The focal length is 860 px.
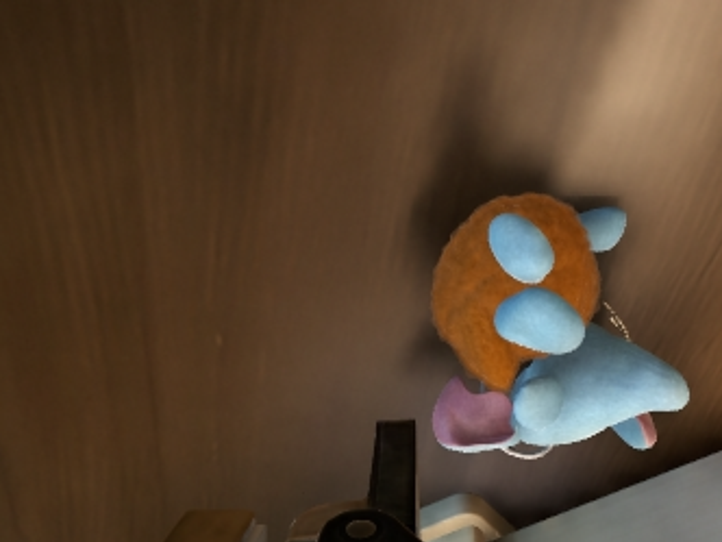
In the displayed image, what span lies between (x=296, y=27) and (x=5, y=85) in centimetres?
6.8

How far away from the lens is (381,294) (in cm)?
24.3

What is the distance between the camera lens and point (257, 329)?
0.827 ft

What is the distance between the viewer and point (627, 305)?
24.3 cm

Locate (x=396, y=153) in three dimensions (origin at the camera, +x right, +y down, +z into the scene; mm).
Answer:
(9, -29, 213)

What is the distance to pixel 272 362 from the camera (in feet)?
0.85

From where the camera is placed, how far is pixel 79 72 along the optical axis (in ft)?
0.67

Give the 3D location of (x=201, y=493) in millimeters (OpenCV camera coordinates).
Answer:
(-54, 77, 302)

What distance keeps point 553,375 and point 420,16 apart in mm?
97

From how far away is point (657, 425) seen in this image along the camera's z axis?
276mm

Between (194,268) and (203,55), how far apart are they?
0.06 m

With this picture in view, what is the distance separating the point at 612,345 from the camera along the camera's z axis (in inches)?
8.57

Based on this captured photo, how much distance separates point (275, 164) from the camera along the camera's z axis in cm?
21.7

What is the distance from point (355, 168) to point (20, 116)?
3.07 inches

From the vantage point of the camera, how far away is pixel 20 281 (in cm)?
24.3

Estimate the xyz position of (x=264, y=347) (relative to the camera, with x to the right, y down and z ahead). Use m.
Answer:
(-0.028, 0.023, 0.257)
